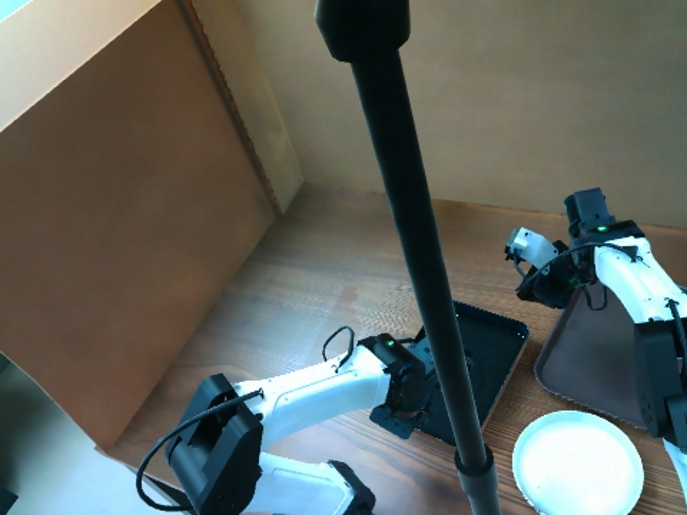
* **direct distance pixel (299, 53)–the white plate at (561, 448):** 36.4 inches
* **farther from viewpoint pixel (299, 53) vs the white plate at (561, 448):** pixel (299, 53)
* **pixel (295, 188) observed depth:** 61.7 inches
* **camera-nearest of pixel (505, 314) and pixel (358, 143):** pixel (505, 314)
